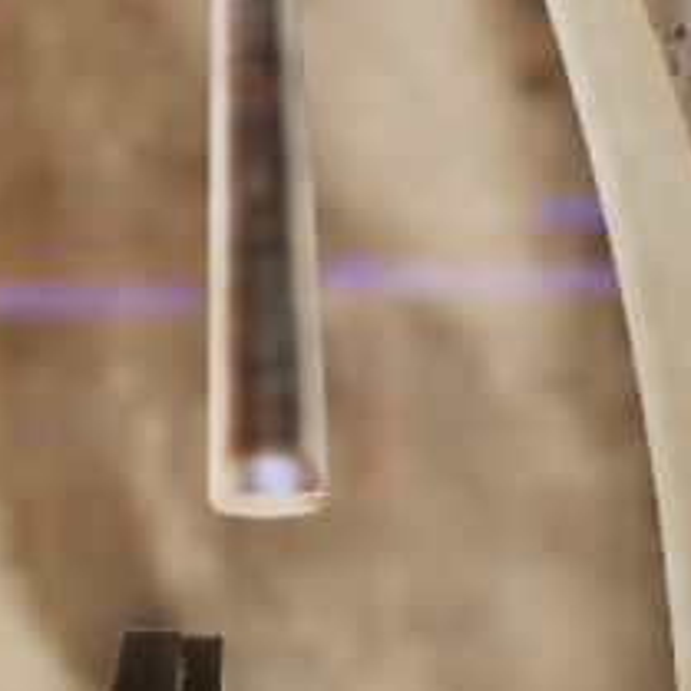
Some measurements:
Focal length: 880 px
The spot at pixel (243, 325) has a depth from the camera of 8.8 cm.
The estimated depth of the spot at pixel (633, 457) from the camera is 11.9 cm.
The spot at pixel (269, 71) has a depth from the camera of 10.1 cm.
